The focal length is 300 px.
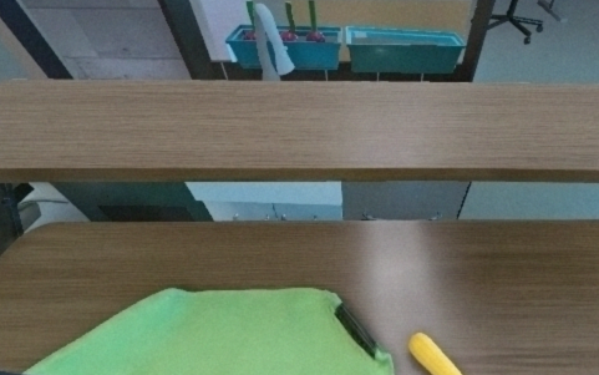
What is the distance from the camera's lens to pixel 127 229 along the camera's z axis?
371 mm

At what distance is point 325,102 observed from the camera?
264mm

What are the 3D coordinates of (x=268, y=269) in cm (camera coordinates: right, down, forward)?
(-2.2, 7.9, 30.3)

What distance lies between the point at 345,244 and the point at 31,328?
0.27 metres

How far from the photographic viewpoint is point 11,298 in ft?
1.10

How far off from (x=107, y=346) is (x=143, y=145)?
15.8 cm

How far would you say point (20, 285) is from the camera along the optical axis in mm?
344

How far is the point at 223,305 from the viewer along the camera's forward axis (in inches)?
11.21

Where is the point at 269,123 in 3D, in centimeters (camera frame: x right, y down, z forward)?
(-1.8, -5.2, 25.2)

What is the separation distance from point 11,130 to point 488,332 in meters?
0.41

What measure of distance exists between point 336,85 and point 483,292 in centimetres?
23.8

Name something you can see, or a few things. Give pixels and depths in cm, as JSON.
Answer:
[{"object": "yellow corn", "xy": [440, 363], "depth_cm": 20.1}]

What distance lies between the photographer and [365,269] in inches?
11.10

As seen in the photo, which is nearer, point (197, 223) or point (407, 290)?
point (407, 290)

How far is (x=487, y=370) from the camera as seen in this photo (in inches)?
8.00

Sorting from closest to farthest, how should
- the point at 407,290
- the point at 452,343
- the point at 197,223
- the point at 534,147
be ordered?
the point at 534,147
the point at 452,343
the point at 407,290
the point at 197,223

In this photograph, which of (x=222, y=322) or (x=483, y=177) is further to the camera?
(x=222, y=322)

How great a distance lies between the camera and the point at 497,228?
11.09 inches
